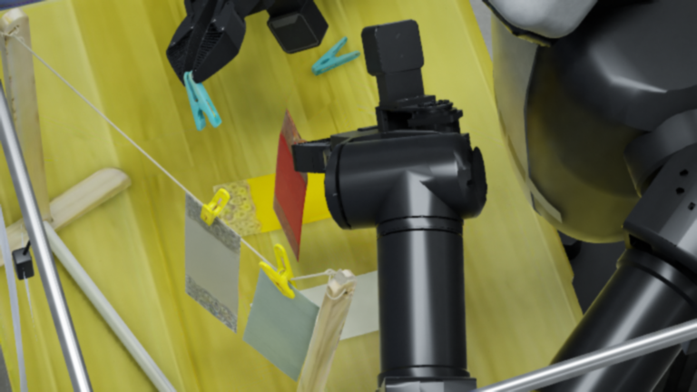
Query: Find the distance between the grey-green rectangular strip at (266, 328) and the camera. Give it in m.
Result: 2.48
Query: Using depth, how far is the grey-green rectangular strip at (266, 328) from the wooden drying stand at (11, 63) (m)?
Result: 0.35
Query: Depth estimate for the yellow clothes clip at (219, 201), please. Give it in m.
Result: 2.35
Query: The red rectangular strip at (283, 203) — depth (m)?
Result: 2.69
